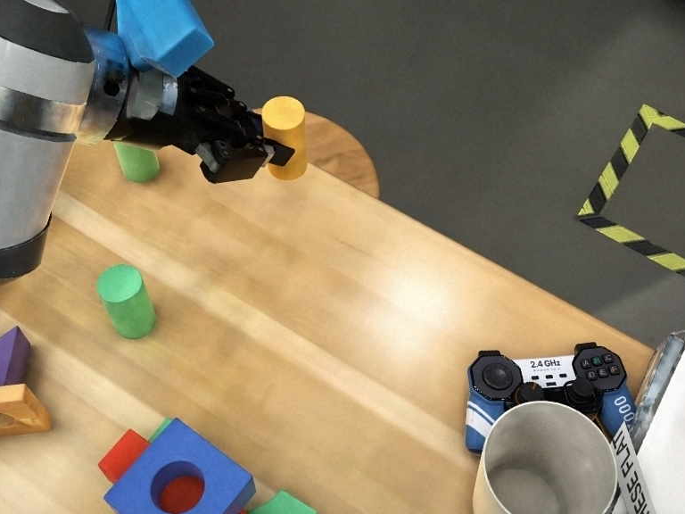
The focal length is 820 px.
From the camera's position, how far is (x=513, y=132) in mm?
2259

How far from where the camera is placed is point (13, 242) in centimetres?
49.9

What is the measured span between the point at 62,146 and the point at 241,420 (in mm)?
321

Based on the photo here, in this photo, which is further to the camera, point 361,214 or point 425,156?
point 425,156

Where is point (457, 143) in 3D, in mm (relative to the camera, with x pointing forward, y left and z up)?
(2233, -312, 309)

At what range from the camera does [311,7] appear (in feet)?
8.166

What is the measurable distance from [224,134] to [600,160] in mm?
1728

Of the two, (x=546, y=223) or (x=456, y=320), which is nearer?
(x=456, y=320)

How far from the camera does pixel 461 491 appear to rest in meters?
0.698

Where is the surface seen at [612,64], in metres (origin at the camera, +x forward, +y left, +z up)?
(2.404, -0.794, 0.566)

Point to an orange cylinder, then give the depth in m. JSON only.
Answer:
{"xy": [275, 113], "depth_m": 0.717}

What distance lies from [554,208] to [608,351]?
145.0 centimetres

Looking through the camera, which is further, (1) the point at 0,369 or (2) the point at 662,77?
(2) the point at 662,77

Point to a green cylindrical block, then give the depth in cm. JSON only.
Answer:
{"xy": [130, 320], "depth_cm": 74.0}

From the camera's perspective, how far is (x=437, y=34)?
2447 millimetres

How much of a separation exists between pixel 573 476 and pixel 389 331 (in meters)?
0.213

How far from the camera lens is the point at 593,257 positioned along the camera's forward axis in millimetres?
2055

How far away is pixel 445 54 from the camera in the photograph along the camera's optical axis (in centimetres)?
240.4

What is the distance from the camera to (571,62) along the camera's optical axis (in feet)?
7.890
